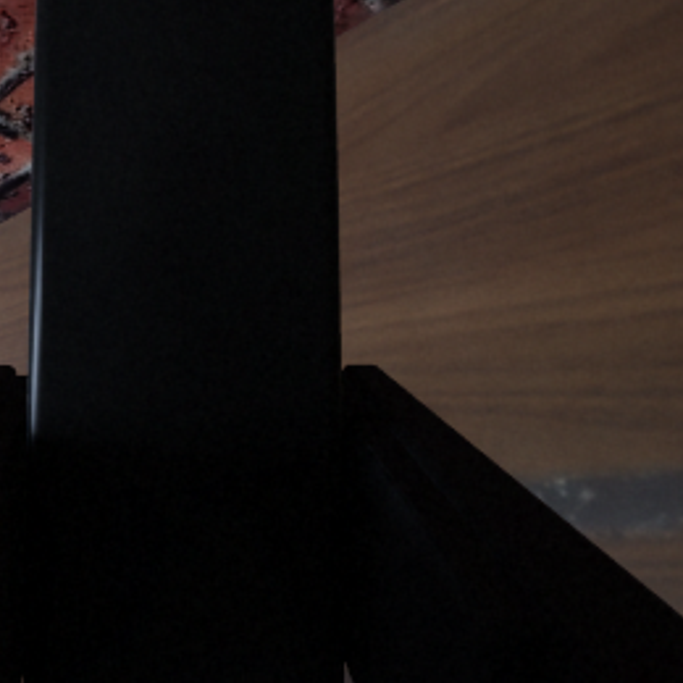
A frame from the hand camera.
How far does the point at column 182, row 137 lie from the point of view of this shot?
5.5 cm
Tell me the distance between the camera and the black stapler located at column 219, row 568.
6.1 cm
Determine the distance from the black stapler located at column 219, row 568 to the point at column 182, row 137.
3.5 cm
From the camera, how far is the point at column 545, row 88?
32.7 cm
What depth does the camera see the point at column 468, row 198 at?
33.3 cm
Next: the point at column 164, row 19 or the point at column 482, row 56, which is closer to the camera?
The point at column 164, row 19
